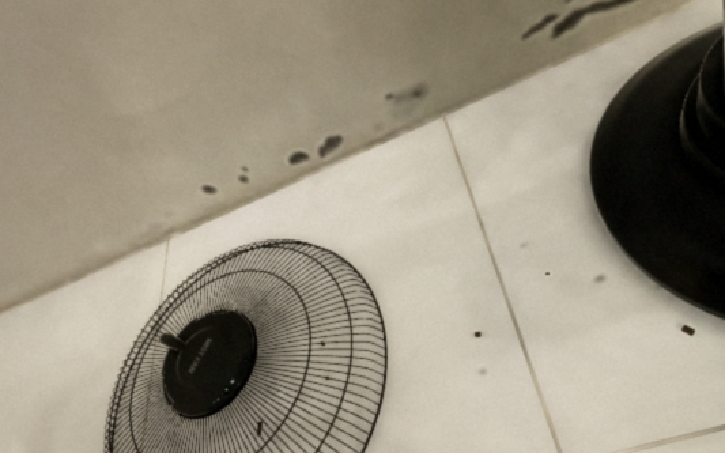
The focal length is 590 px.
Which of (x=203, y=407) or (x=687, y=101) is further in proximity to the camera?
(x=203, y=407)

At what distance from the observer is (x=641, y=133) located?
1.622 ft

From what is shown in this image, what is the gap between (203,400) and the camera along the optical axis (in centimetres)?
51.4

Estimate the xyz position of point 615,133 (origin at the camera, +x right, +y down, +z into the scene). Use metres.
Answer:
(0.214, -0.079, 0.513)

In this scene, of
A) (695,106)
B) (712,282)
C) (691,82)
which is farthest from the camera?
(691,82)

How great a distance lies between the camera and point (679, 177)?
1.492ft

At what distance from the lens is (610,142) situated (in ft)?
1.69

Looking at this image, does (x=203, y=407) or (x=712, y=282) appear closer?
(x=712, y=282)

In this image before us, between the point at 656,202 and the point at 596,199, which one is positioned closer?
the point at 656,202

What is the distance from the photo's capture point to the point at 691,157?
45.3 cm

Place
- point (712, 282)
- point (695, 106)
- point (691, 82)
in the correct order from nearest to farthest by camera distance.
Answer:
point (712, 282) < point (695, 106) < point (691, 82)

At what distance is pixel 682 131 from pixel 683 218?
0.07m

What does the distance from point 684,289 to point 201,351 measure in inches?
15.64

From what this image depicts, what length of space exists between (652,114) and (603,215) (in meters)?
0.09

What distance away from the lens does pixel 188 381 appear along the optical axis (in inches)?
20.84

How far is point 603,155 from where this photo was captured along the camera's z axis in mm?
514

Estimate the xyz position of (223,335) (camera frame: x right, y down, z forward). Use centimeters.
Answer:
(-13.0, 10.1, 54.3)

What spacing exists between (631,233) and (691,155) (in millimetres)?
71

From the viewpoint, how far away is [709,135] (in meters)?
0.43

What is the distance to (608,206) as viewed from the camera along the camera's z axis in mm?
490

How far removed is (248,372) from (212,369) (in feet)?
0.11

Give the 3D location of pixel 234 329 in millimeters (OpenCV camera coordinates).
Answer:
(-120, 95, 544)

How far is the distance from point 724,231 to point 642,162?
0.274 ft
